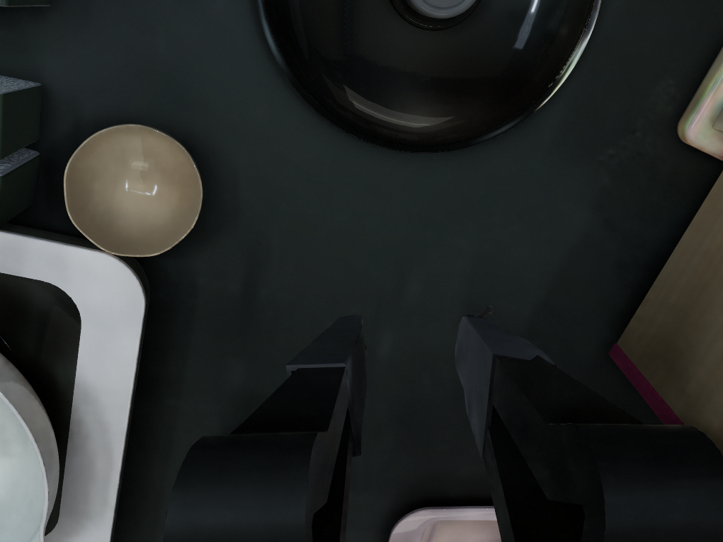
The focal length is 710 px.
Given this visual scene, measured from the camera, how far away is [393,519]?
0.33 m

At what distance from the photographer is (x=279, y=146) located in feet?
0.88

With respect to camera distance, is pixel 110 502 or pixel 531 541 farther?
pixel 110 502

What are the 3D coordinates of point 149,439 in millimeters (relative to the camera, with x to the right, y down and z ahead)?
(-91, 73, 308)

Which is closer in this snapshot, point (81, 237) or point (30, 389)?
point (30, 389)

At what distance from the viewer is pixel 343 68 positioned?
0.25m

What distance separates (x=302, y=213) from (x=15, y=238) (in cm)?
10.1

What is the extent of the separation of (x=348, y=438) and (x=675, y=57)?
0.667 ft

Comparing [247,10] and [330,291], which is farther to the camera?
[330,291]

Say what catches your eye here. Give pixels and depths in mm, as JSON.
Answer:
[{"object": "beige half egg shell", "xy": [154, 173], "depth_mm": 266}]

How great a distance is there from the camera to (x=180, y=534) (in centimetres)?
9.1

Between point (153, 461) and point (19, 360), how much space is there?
0.273ft

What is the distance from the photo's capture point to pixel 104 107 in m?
0.26

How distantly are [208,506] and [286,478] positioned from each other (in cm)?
1.0

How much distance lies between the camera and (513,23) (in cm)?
24.3

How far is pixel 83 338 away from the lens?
253 millimetres

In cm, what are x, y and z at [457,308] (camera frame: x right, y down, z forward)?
(4.0, 1.5, 29.5)

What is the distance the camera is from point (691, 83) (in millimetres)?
268
